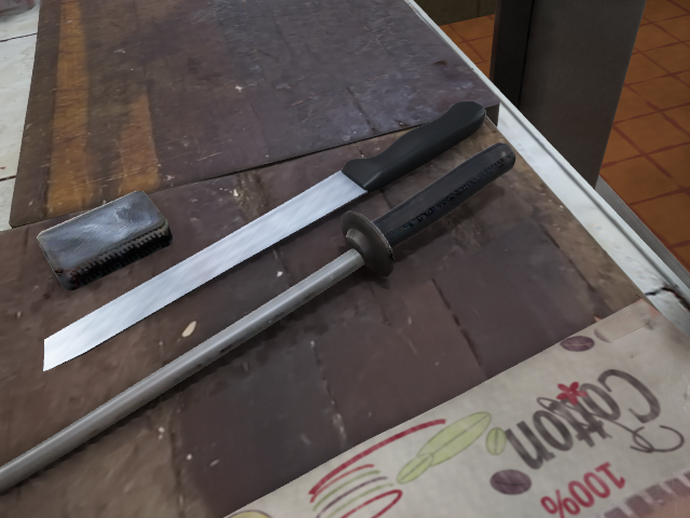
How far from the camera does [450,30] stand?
2616 millimetres

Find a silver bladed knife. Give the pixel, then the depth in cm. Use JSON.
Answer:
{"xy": [327, 191], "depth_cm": 44.1}

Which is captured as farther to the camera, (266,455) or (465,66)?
(465,66)

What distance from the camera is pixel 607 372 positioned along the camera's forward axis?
0.323 meters

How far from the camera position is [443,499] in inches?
11.16

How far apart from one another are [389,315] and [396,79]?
10.79 inches

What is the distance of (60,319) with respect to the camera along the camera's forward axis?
0.384 meters

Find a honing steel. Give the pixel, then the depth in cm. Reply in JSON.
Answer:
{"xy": [389, 227], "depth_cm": 37.2}

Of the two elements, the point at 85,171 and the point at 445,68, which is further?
the point at 445,68

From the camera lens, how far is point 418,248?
40.5cm

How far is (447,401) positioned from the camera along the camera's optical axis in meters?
0.321

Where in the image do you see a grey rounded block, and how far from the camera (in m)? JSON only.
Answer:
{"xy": [143, 233], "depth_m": 0.407}

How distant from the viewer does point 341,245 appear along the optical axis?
0.413 meters

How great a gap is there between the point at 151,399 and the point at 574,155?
0.883 m

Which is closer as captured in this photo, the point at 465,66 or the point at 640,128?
the point at 465,66

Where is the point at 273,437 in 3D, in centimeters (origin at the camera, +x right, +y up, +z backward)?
(-3.8, -9.4, -31.9)

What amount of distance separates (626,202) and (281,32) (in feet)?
4.742

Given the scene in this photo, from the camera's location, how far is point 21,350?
368 millimetres

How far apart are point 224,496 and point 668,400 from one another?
228 millimetres

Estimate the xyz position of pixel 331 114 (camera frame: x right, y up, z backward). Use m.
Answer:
(-0.012, 0.124, -0.523)
